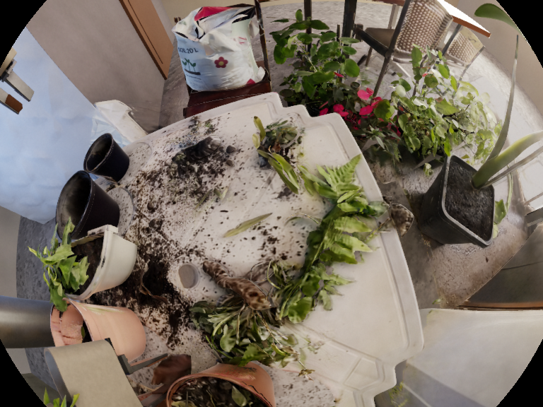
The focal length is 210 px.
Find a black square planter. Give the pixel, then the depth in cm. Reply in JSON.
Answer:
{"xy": [466, 203], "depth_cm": 64.2}

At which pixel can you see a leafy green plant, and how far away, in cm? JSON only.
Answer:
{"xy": [430, 80], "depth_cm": 59.1}

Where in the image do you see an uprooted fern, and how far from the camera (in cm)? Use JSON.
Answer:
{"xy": [293, 307], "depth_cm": 26.6}

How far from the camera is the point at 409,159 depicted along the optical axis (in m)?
0.906

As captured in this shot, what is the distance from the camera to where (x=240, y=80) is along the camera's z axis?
802mm

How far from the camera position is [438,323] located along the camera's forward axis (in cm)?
49.6

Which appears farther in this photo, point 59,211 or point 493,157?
point 493,157

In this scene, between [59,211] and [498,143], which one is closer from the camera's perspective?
[59,211]

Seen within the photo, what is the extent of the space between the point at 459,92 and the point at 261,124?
118.5cm

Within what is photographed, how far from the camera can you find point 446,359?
0.288 m

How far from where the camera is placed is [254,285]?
0.286 meters

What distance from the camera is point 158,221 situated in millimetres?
344

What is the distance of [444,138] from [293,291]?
0.928 metres

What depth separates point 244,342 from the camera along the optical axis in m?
0.256

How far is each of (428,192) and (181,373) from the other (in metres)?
1.250

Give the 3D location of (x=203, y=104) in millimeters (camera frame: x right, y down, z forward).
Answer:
(-311, -453, 846)

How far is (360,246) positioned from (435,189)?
0.874 meters

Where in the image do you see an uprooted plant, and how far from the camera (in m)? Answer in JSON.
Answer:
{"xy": [256, 335], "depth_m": 0.255}

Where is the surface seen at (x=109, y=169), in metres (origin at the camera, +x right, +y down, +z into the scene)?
(-0.350, -0.073, 0.355)

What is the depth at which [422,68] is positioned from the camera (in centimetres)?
55.1
